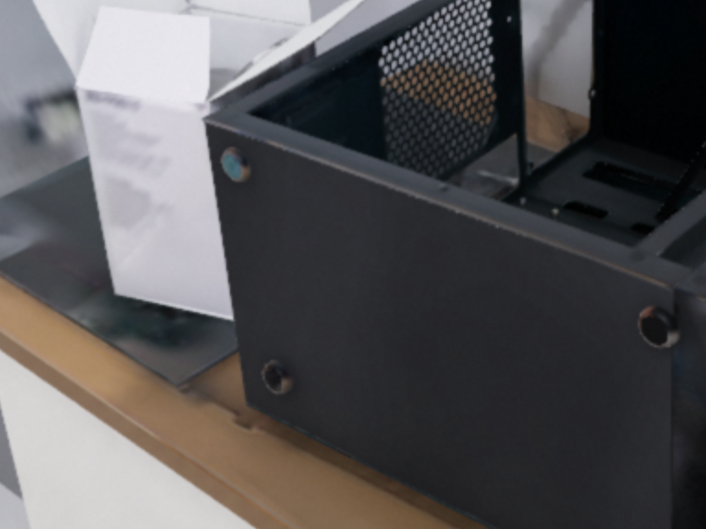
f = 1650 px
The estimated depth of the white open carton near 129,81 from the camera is 92.8 cm.
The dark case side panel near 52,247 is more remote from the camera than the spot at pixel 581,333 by 37.9 cm.
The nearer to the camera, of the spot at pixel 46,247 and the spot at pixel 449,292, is the spot at pixel 449,292.
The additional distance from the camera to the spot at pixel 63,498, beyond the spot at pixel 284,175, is 30.4 cm.
